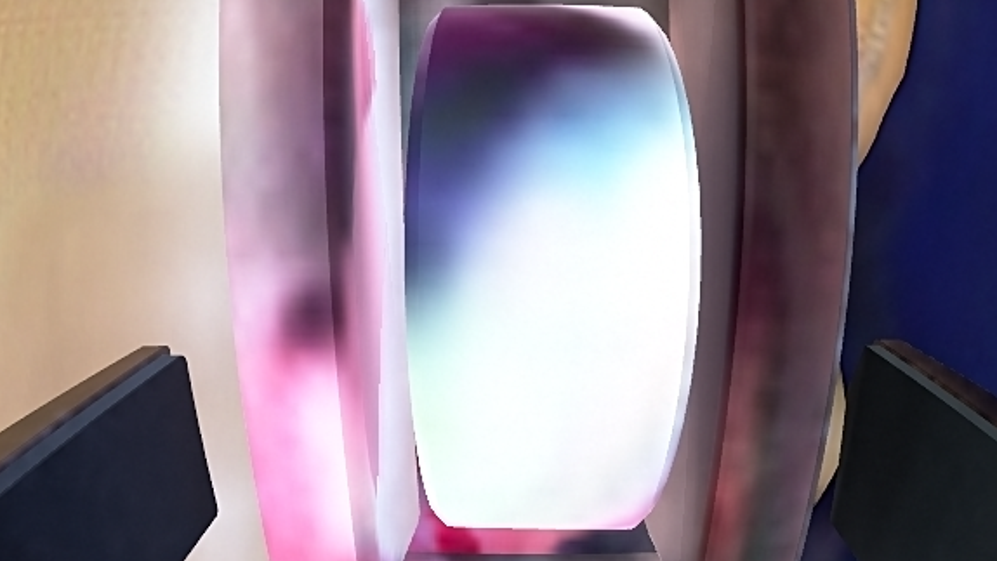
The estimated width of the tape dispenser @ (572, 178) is 17 mm.
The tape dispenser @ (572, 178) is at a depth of 36 mm.
